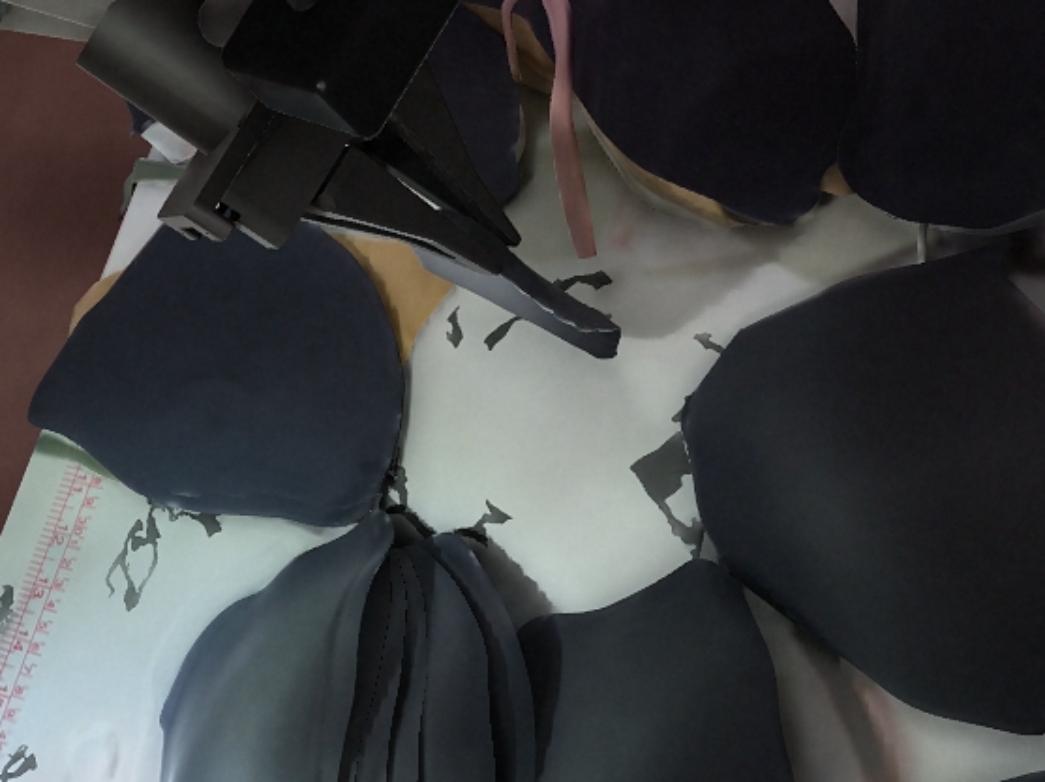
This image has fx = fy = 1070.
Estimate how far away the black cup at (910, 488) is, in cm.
36.4
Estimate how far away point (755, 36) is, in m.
0.397
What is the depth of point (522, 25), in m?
0.445
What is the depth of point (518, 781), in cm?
35.6
